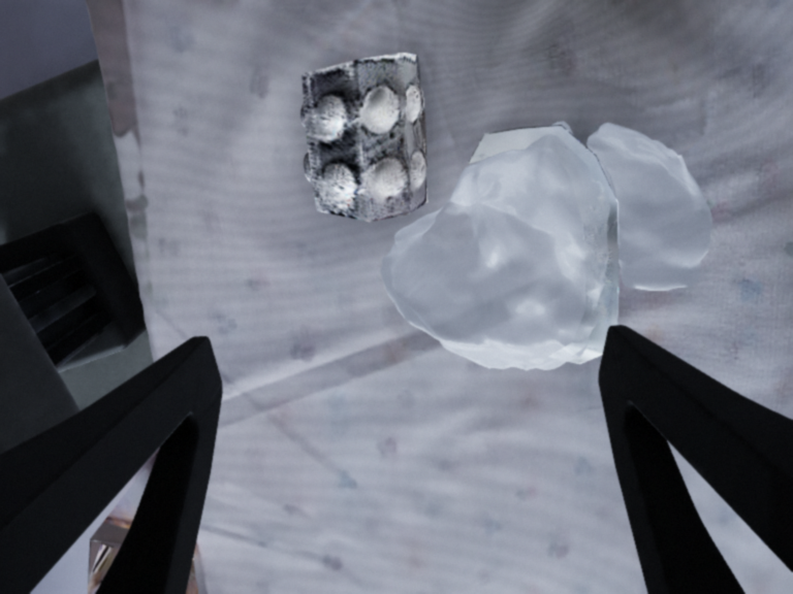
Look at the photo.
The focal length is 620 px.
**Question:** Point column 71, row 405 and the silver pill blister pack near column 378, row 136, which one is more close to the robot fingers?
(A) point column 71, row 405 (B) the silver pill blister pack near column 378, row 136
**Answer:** (B)

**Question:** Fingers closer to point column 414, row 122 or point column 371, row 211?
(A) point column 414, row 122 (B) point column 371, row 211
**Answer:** (B)

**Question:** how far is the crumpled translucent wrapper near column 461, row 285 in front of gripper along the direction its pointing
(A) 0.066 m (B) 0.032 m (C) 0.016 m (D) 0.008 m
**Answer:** (A)

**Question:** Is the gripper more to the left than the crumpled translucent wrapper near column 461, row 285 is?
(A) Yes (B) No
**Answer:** (A)

